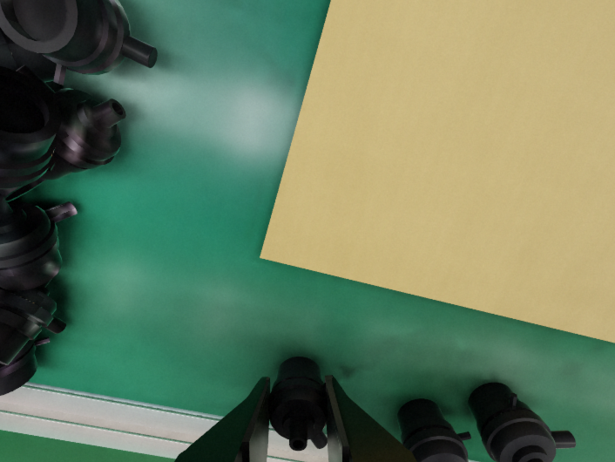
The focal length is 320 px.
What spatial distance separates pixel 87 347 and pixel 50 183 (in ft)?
0.327

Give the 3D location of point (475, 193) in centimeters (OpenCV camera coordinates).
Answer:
(8.4, -1.9, 16.4)

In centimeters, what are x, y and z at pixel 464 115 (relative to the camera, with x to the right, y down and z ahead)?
(7.3, -5.4, 15.1)

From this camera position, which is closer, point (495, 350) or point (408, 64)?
point (408, 64)

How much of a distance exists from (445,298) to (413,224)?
1.93 inches

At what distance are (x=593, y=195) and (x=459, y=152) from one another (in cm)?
7.4

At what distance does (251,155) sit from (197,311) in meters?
0.096

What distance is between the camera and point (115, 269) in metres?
0.178

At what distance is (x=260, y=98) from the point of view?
150 mm

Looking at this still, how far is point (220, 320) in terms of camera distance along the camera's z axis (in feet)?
0.621

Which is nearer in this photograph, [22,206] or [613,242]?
[22,206]

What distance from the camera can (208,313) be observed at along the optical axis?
0.616ft

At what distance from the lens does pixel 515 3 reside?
13.7 centimetres

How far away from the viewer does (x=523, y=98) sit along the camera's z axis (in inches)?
5.88

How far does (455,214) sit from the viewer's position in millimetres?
167

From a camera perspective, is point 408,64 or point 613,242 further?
point 613,242

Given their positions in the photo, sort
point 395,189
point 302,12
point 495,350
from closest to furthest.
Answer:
1. point 302,12
2. point 395,189
3. point 495,350

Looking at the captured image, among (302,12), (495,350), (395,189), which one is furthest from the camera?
(495,350)

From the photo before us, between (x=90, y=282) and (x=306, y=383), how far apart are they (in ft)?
0.433

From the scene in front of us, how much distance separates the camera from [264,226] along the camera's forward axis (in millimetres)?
171

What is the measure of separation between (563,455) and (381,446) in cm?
19.5

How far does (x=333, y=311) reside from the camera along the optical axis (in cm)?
18.8

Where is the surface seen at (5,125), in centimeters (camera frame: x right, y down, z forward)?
(-9.5, -3.3, 10.0)
